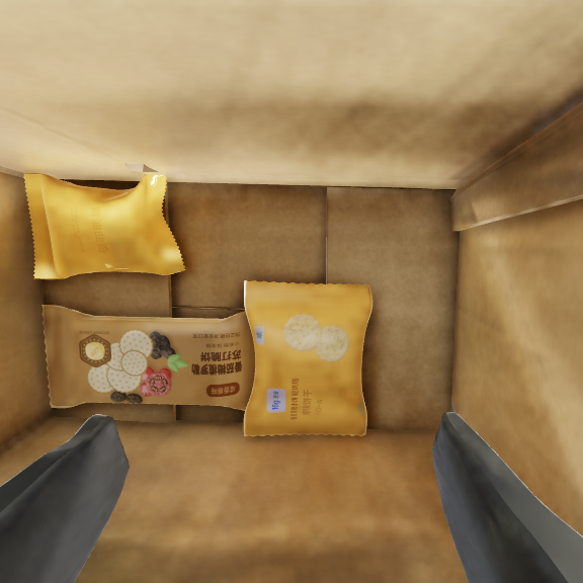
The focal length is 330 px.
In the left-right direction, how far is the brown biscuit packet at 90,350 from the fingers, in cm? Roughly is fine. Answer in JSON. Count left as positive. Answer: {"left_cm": 13}
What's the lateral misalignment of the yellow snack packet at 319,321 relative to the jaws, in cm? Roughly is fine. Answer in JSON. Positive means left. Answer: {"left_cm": -1}
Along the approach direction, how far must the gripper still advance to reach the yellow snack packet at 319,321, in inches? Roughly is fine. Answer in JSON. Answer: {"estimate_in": 4}
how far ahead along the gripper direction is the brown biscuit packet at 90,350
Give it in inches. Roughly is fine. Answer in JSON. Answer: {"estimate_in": 4}
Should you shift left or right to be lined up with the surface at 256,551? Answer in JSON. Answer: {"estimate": "left"}
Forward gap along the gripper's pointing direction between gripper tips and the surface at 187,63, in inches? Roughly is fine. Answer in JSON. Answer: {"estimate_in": 1}
